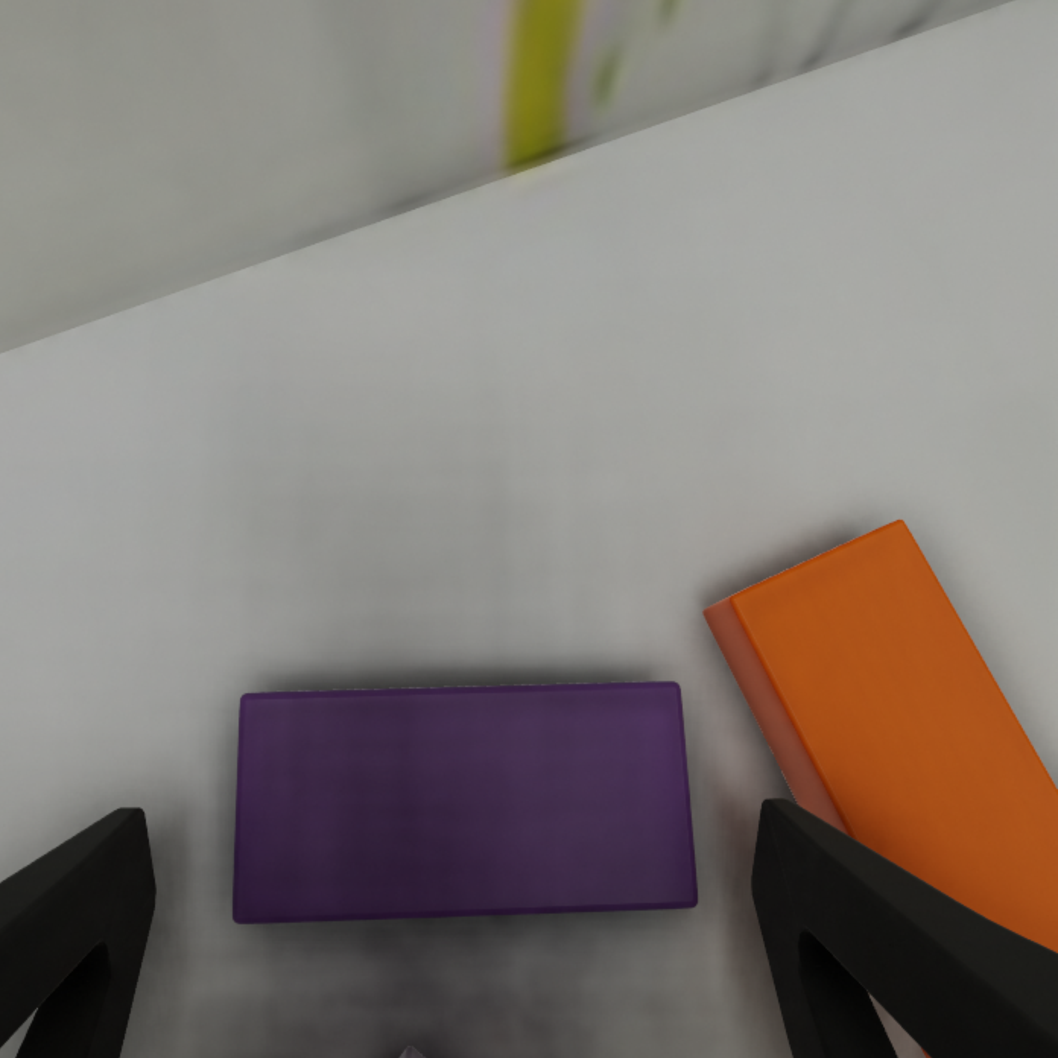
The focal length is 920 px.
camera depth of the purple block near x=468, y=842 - 11.6cm.
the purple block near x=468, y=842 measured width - 2.8cm.
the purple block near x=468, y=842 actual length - 5.8cm.
